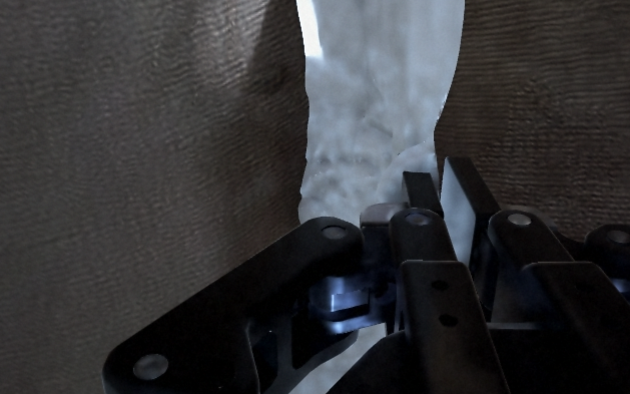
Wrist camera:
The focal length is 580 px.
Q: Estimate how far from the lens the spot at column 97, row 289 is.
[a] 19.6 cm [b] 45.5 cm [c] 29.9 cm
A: c
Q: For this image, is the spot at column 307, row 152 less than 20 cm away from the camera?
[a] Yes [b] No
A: b
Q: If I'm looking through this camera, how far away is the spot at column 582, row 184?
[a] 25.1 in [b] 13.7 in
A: b
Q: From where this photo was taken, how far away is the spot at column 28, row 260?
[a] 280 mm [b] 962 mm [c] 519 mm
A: a
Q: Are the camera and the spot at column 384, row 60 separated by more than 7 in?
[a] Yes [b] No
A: a
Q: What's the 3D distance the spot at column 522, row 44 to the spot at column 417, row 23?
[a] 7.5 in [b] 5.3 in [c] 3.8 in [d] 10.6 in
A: a
